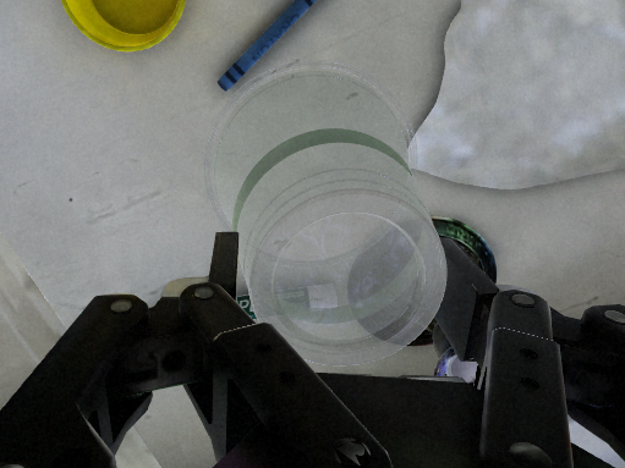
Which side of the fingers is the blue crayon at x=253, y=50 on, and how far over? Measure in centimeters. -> The lateral shift required before the jaws line up with the blue crayon at x=253, y=50 is 2.4cm left.
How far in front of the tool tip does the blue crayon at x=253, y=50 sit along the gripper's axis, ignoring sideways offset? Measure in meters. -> The forward offset of the blue crayon at x=253, y=50 from the gripper's fingertips along the tool axis is 0.129m.
